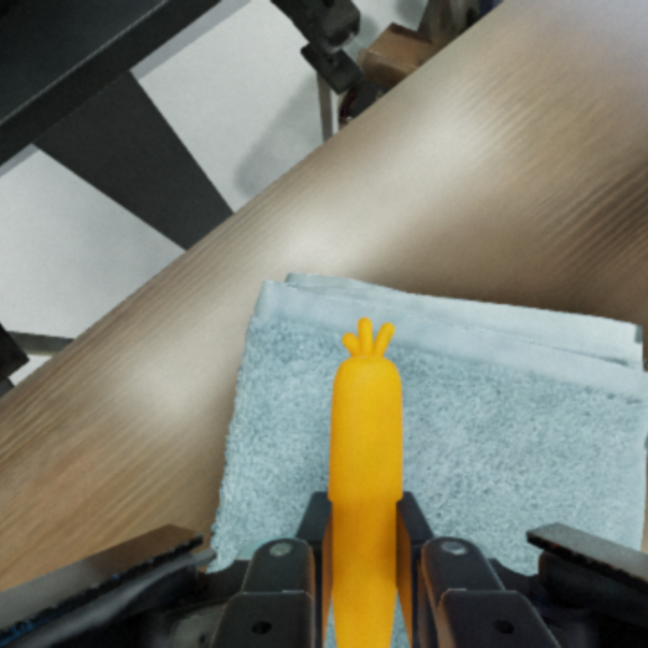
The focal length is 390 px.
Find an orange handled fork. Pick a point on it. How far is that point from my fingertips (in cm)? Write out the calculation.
Where the fingertips would meet: pixel (361, 526), depth ≈ 11.8 cm
Orange handled fork: pixel (360, 513), depth ≈ 10.5 cm
Ahead = object depth - fingertip depth = 10.5 - 11.8 = -1.3 cm
Right of the fingertips ≈ -0.1 cm
Down from the fingertips ≈ -1.0 cm
Distance = √(ahead² + right² + down²) = √((-1.3)² + (-0.1)² + (-1.0)²) = 1.6 cm
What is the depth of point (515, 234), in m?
0.189
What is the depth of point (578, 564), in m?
0.066
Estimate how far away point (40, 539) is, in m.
0.168
